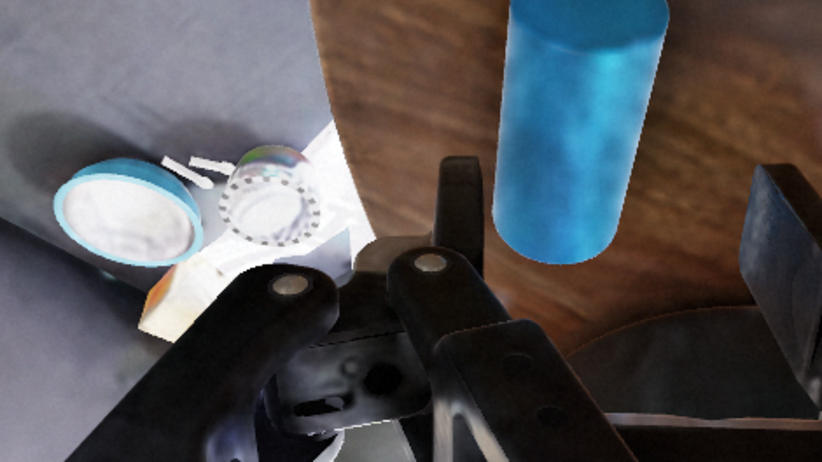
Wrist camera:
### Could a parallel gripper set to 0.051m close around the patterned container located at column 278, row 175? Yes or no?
No

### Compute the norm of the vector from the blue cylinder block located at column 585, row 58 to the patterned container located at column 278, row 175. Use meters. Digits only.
1.016

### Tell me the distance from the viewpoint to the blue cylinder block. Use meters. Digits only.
0.161

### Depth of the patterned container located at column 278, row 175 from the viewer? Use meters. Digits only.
1.149

